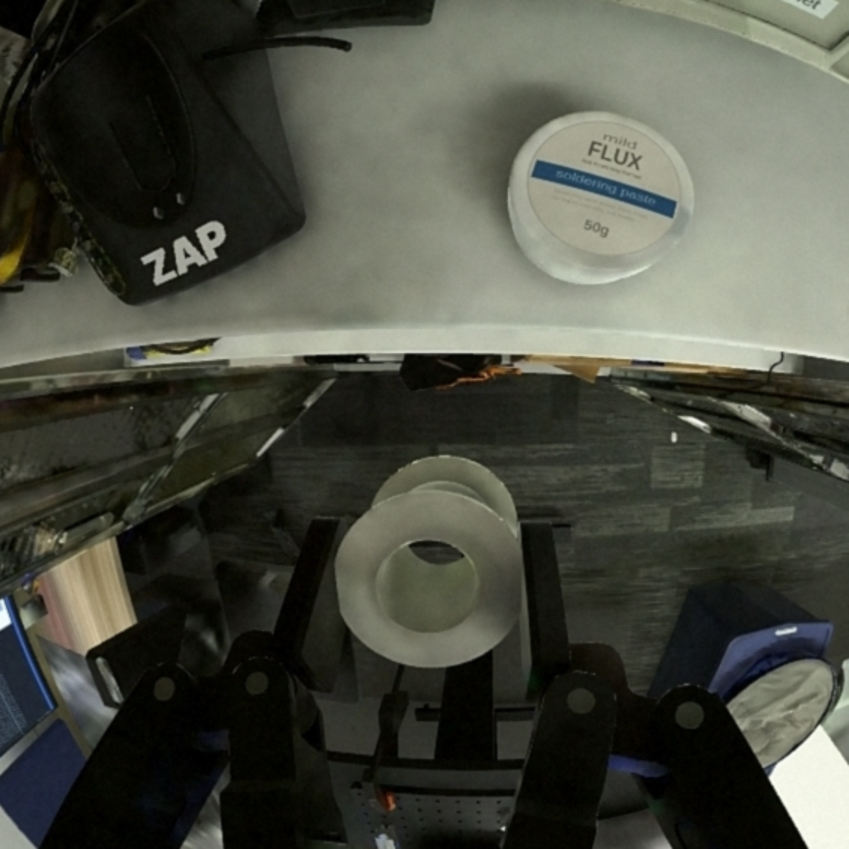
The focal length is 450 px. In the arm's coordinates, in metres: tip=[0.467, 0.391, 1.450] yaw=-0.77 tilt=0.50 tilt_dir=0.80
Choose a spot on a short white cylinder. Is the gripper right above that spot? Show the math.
Short white cylinder: pixel (639, 199)
Where the gripper would land: (479, 378)
Error right in the image ≈ 0.059 m
Error up in the image ≈ 0.093 m
Image right, in the arm's axes = (cos(yaw), sin(yaw)) = (cos(-0.77), sin(-0.77)) = (0.718, -0.696)
Image up, in the arm's axes = (-sin(yaw), cos(yaw)) = (0.696, 0.718)
Move = error right × image right + error up × image up = 0.059 × (0.718, -0.696) + 0.093 × (0.696, 0.718) = (0.107, 0.026) m
New position = tip + move = (0.467, 0.391) + (0.107, 0.026) = (0.574, 0.417) m
Distance to move = √(0.107² + 0.026²) = 0.110 m
Lined up (within 0.02 m)? 0.110 ≥ 0.02, so no
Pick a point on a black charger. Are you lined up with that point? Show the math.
Black charger: pixel (125, 172)
Where the gripper would land: (479, 378)
Error right in the image ≈ -0.118 m
Error up in the image ≈ 0.119 m
Image right, in the arm's axes = (cos(yaw), sin(yaw)) = (cos(-0.77), sin(-0.77)) = (0.718, -0.696)
Image up, in the arm's axes = (-sin(yaw), cos(yaw)) = (0.696, 0.718)
Move = error right × image right + error up × image up = -0.118 × (0.718, -0.696) + 0.119 × (0.696, 0.718) = (-0.002, 0.168) m
New position = tip + move = (0.467, 0.391) + (-0.002, 0.168) = (0.465, 0.559) m
Distance to move = √((-0.002)² + 0.168²) = 0.168 m
Lined up (within 0.02 m)? 0.168 ≥ 0.02, so no
